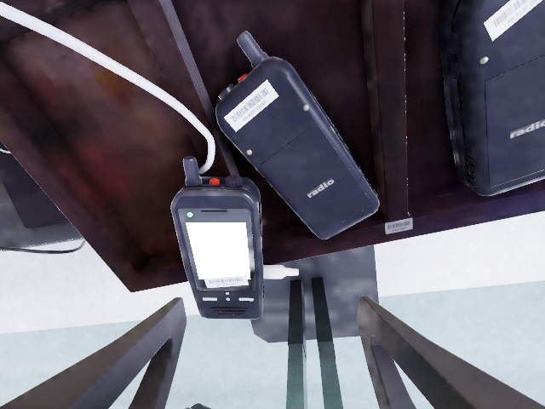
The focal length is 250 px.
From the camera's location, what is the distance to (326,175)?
164 mm

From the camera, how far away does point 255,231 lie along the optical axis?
165 millimetres

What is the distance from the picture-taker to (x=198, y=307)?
207mm

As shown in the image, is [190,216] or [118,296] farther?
[118,296]

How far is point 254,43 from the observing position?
0.448 feet

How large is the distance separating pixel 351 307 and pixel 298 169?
1.162 meters

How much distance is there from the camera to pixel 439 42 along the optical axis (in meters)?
0.150

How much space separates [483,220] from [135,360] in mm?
231

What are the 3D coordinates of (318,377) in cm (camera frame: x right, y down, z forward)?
(29.8, 111.4, 163.0)

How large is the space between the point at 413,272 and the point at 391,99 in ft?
4.744

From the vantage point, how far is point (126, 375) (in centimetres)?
6.7

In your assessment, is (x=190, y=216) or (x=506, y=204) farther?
(x=506, y=204)

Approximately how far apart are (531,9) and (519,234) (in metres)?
1.581

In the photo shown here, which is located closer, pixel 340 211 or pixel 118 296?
pixel 340 211

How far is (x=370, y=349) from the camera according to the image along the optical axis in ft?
0.307

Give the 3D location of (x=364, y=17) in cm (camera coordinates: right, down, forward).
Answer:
(5.1, -10.2, 13.9)

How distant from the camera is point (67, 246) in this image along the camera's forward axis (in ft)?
4.952
